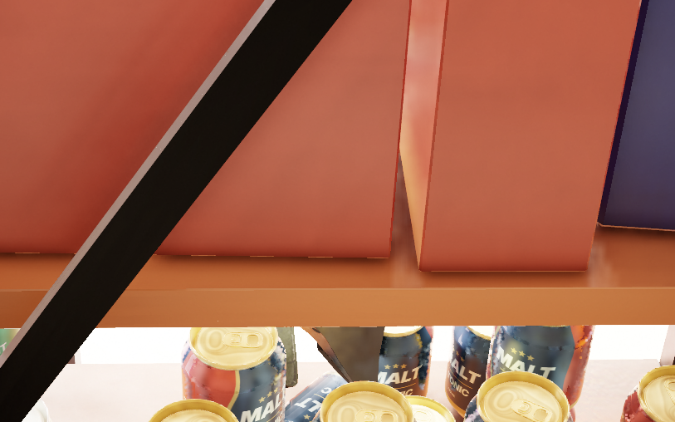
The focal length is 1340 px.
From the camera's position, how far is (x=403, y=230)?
0.636 meters

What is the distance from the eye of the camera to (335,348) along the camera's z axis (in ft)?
2.960

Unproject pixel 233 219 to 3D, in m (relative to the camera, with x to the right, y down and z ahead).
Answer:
(-0.046, 0.004, 0.599)

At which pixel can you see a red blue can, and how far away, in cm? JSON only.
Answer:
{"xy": [668, 404], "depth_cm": 78.8}

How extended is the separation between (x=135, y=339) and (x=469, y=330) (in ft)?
5.433

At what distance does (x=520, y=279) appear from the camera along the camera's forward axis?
0.610 meters

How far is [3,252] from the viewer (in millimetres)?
607

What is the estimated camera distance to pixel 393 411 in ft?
2.538

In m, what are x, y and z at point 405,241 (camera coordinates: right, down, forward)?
(0.032, 0.014, 0.629)

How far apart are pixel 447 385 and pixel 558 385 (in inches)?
6.24

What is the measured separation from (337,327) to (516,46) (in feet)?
1.280

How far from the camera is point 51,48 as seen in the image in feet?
1.785

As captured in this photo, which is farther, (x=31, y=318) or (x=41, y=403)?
(x=41, y=403)

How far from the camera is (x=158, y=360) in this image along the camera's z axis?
2.498 meters

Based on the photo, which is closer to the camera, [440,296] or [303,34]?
[303,34]

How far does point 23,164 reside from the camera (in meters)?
0.578

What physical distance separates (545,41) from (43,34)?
20.2 centimetres

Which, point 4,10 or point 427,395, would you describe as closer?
point 4,10
